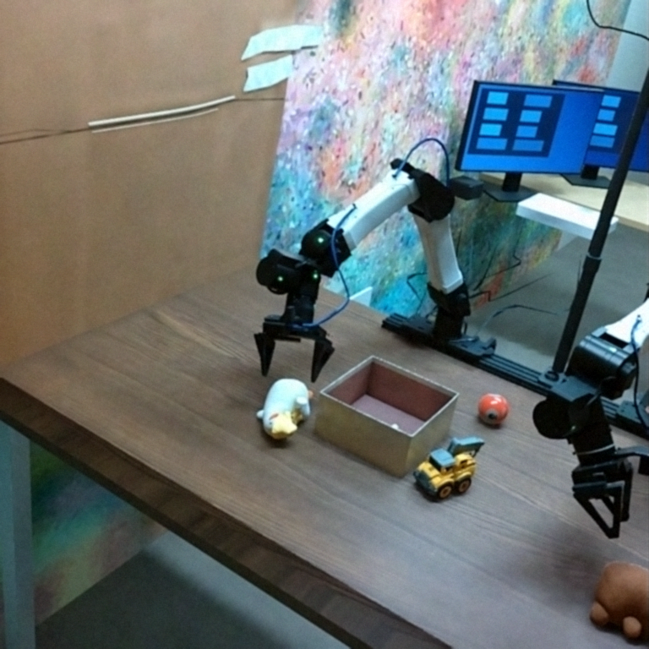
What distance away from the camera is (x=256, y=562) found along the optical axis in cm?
117.8

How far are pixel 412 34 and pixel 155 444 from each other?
155.6cm

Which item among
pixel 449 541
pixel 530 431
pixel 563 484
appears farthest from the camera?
pixel 530 431

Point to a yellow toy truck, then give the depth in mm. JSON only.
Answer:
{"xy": [449, 464], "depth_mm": 1348}

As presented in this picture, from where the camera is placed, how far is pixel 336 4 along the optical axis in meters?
2.015

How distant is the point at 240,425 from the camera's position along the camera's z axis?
4.829ft

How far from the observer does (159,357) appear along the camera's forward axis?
163.7 centimetres

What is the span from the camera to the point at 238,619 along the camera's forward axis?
2.040 m

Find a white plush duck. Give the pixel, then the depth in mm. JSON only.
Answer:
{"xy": [288, 399], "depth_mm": 1457}

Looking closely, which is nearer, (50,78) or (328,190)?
(50,78)

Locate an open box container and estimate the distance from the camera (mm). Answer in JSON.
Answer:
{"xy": [363, 404], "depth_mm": 1587}

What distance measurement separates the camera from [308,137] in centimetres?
213.1

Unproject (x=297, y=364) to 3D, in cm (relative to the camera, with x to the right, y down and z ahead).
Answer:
(-5.5, 8.4, 169.2)

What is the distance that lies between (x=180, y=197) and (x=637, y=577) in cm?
116.6

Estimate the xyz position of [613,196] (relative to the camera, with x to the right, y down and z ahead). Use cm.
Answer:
(54.8, -24.3, 154.3)

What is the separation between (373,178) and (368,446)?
1295 millimetres

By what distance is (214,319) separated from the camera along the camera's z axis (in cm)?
181.6

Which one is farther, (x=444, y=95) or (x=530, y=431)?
(x=444, y=95)

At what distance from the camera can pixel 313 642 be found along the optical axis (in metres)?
2.011

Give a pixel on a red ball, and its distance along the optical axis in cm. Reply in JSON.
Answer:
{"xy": [488, 406], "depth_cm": 156.7}

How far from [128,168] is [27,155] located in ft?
0.801
